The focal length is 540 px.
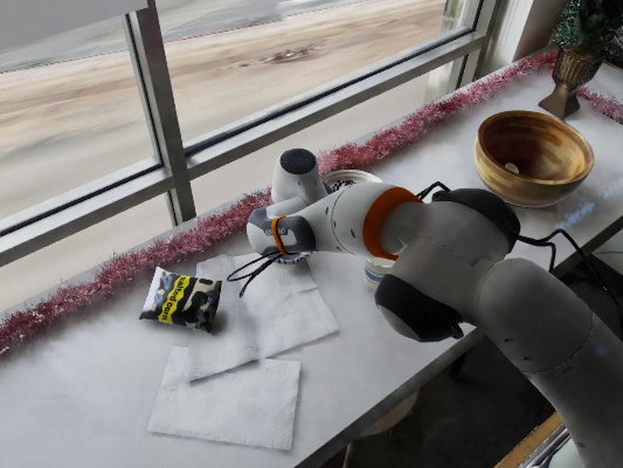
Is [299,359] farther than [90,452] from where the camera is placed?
Yes

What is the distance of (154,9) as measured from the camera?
1097mm

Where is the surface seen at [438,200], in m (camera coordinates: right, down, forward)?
(0.167, -0.044, 0.708)

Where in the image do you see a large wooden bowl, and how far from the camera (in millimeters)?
(521, 138), 1538 millimeters

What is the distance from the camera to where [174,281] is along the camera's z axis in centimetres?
118.7

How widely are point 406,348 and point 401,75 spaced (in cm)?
97.5

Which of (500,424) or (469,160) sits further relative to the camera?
(500,424)

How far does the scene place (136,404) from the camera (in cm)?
107.0

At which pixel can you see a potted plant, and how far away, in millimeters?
[589,50], 1579 millimeters

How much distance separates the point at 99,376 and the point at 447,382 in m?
1.334

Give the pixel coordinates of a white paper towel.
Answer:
(221, 414)

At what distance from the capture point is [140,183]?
1.393m

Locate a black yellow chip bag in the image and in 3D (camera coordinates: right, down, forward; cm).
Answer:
(173, 294), at (-30.0, 13.1, 117.4)

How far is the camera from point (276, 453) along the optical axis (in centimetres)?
101.6

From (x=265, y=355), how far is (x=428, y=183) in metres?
0.687

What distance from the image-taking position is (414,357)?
1156 mm

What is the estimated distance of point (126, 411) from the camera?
1.060 m

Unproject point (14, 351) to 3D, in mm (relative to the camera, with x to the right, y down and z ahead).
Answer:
(-625, 247, 1136)

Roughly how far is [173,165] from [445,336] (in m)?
0.950

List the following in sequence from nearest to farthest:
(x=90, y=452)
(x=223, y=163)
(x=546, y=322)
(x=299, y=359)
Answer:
(x=546, y=322)
(x=90, y=452)
(x=299, y=359)
(x=223, y=163)

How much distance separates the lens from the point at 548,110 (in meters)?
1.742
